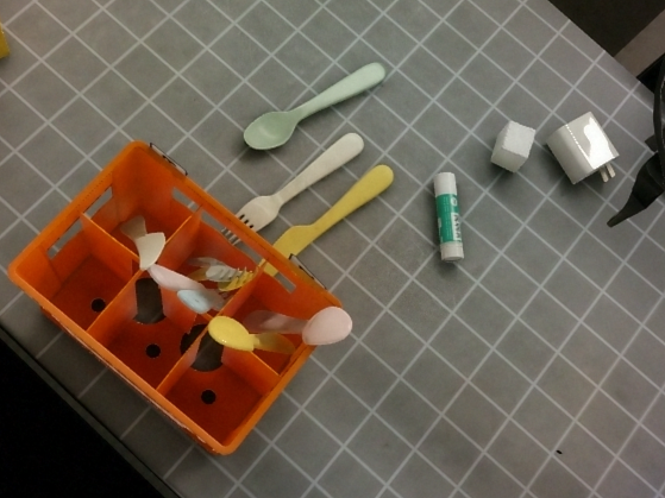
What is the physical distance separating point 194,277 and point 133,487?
0.795 meters

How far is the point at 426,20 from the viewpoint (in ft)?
2.631

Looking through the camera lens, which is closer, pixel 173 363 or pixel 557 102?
pixel 173 363

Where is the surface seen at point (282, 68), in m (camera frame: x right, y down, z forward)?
(-0.048, -0.172, 0.755)

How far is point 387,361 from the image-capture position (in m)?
0.696

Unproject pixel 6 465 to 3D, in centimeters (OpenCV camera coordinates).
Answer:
(-53.2, 35.4, 127.3)

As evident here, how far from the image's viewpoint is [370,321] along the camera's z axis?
703mm

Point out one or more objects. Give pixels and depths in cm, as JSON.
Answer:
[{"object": "white fork", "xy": [258, 210], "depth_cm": 69.5}, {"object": "yellow knife", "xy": [364, 186], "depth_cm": 72.9}, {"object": "green spoon", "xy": [267, 127], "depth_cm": 73.0}]

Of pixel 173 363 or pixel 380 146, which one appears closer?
pixel 173 363

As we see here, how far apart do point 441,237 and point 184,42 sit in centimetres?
30.1

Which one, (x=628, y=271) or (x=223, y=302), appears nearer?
(x=223, y=302)

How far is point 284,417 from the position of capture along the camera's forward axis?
2.181ft

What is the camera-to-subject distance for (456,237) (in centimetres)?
72.1

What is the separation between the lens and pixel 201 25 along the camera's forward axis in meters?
0.750

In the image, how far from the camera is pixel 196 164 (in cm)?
71.1

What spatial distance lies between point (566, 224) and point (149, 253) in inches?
16.51

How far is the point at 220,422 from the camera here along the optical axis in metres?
0.648

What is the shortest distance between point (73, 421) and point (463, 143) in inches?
34.31
